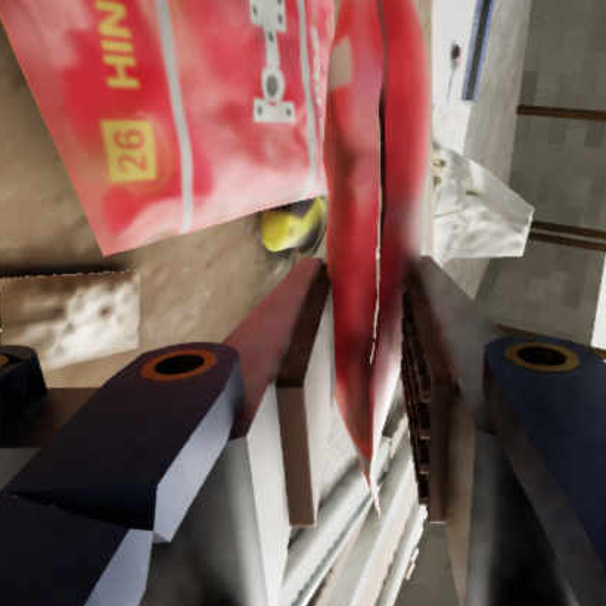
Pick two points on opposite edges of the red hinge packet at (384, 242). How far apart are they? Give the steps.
Actual size ≈ 1.8 cm
Edge pixels: (326, 242), (423, 242)
Size in the image = 423 - 326 = 97 px
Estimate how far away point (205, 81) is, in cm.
14.7
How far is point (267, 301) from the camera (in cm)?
7.1
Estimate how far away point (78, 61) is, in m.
0.122
